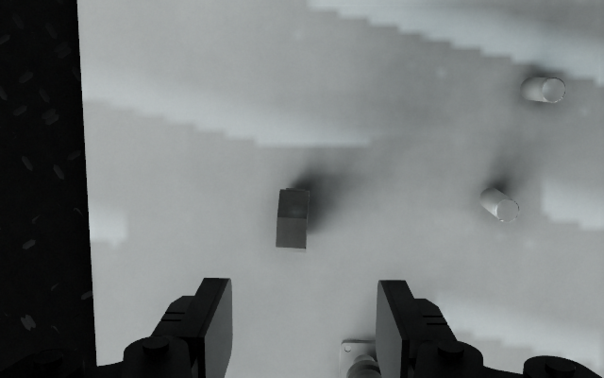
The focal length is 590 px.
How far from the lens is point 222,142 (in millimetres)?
204

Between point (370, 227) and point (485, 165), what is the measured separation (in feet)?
0.15

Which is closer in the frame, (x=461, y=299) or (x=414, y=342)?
(x=414, y=342)

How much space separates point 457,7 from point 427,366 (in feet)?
0.43

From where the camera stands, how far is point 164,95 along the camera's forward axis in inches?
7.94

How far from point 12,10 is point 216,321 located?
14.1 centimetres

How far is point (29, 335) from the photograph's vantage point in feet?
0.74

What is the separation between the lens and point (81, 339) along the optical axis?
226mm

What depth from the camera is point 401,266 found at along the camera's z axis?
211 mm

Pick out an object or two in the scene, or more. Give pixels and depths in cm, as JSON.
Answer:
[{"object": "dark grey angular block", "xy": [296, 219], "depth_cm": 18.2}]

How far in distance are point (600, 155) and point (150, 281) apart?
165 mm

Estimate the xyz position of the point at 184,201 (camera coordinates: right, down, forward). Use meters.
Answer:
(-0.042, 0.005, 0.209)

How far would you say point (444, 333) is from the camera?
13.1cm

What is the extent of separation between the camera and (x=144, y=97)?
202 millimetres

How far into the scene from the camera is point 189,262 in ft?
0.70

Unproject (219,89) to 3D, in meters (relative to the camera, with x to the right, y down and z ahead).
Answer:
(-0.028, -0.034, 0.201)

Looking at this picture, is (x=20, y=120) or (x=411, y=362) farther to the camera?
(x=20, y=120)

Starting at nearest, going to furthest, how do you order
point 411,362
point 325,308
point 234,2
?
point 411,362 → point 234,2 → point 325,308
